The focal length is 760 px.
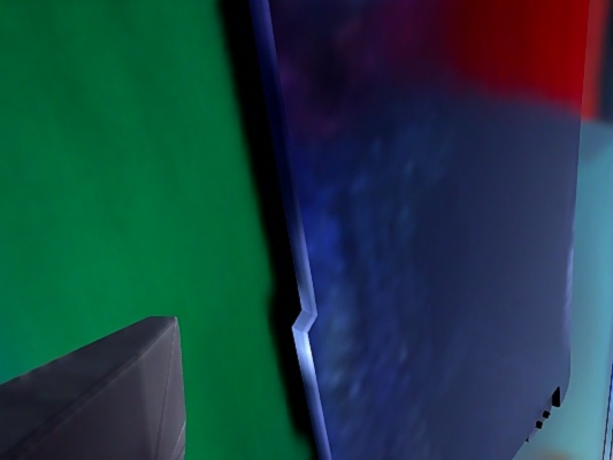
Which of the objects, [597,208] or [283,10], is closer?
[283,10]

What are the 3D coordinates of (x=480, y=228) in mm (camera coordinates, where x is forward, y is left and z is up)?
(307, -70, 1)

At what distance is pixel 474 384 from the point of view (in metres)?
0.346

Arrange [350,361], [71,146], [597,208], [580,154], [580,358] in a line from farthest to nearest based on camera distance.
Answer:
1. [580,358]
2. [597,208]
3. [580,154]
4. [350,361]
5. [71,146]

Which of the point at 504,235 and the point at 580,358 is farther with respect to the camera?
the point at 580,358

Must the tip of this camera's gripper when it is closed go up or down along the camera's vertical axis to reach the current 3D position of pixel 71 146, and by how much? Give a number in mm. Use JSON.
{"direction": "up", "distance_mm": 34}

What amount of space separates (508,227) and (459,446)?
0.105 m

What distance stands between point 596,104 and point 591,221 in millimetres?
85

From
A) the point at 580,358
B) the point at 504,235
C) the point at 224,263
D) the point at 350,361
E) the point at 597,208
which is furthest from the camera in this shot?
the point at 580,358

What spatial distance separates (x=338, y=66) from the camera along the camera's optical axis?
0.208m

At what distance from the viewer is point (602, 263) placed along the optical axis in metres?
0.528

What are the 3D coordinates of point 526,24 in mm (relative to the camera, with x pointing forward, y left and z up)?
(287, -83, 77)

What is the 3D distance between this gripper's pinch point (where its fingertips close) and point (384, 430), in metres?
0.226

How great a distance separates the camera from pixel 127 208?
19.6 cm

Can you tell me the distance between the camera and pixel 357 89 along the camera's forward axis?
0.217 m

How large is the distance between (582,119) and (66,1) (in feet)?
1.084

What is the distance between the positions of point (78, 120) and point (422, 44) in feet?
0.366

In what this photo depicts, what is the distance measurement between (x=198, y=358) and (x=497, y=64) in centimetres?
15.1

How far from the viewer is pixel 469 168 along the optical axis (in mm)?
286

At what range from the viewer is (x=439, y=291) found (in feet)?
0.969

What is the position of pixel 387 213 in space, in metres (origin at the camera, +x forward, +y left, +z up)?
(0.250, -0.026, 0.005)

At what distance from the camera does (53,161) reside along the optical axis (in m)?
0.176

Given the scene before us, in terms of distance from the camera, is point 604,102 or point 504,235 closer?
point 504,235

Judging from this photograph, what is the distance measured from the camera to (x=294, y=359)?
0.896ft

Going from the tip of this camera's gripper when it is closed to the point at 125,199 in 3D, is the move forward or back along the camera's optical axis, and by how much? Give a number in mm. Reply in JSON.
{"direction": "forward", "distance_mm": 120}

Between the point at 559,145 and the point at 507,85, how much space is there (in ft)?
0.236

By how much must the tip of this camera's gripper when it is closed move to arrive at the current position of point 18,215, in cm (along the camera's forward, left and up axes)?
(9.8, 7.7, 1.7)
